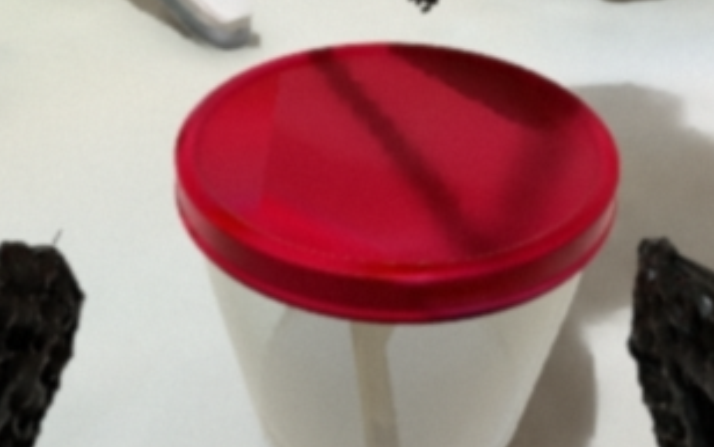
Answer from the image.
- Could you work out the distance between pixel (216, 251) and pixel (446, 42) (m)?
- 0.318 meters
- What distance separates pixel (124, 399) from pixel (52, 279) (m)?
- 0.102 meters
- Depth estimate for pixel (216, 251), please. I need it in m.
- 0.119 meters
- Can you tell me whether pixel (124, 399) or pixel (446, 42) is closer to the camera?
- pixel (124, 399)
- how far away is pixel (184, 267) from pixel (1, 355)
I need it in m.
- 0.145 meters
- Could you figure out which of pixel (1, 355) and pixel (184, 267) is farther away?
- pixel (184, 267)
